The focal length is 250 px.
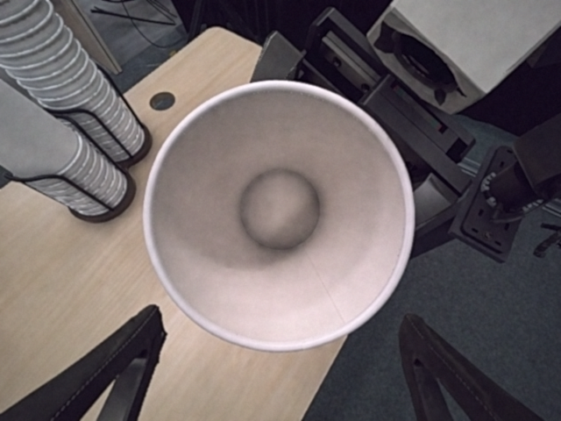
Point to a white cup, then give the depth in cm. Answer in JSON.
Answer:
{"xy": [266, 212], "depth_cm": 18.4}

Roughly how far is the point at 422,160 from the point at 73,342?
0.460 m

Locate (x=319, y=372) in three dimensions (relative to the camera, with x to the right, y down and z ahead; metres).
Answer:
(0.050, 0.209, 0.329)

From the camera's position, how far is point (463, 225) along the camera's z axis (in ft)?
1.301

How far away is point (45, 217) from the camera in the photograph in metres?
0.417

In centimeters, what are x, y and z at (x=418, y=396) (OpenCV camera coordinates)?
(4.5, 6.0, 8.3)

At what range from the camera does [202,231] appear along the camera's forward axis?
0.119m

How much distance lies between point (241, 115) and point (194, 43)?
63.3cm

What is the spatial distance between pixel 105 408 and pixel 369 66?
17.3 cm

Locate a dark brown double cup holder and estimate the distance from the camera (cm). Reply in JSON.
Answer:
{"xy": [124, 203], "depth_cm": 41.3}

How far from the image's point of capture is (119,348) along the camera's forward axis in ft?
0.237

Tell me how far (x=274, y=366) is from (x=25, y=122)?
1.306ft

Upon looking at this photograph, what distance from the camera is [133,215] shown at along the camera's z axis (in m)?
0.418

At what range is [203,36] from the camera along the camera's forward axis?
59.8 cm

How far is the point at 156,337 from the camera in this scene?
9.2cm

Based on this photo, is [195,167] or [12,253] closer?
[195,167]

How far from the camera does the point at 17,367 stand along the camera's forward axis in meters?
0.333

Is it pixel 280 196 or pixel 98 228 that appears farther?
pixel 98 228

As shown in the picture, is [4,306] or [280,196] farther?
[4,306]
